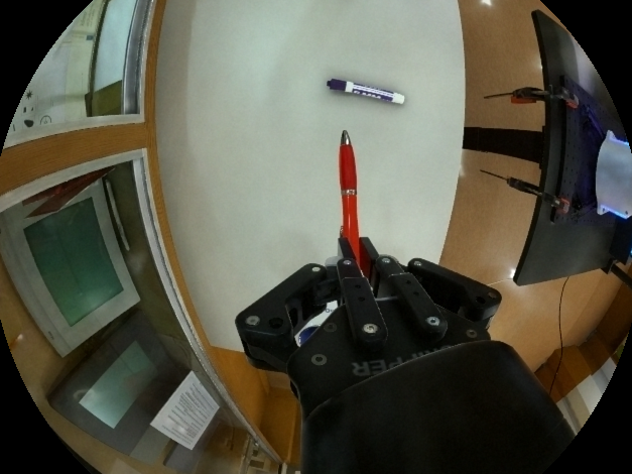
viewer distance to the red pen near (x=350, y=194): 0.166m
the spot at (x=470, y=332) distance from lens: 0.071m
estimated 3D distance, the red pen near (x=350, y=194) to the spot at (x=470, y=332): 0.124m
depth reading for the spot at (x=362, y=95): 0.300m
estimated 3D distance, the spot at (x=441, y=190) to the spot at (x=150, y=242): 0.502m
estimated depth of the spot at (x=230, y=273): 0.458m
